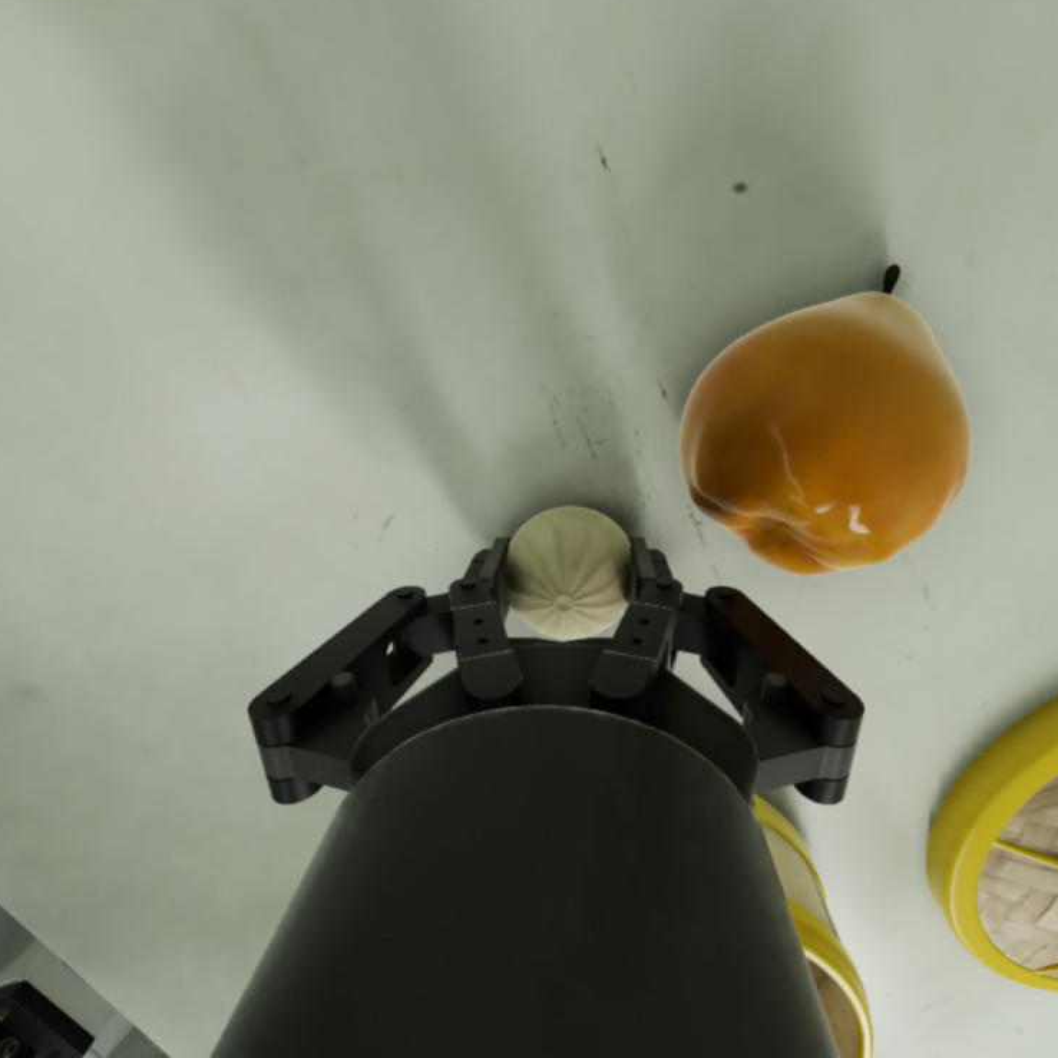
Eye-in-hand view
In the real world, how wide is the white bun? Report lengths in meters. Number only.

0.044

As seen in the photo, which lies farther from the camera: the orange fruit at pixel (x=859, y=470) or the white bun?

white bun

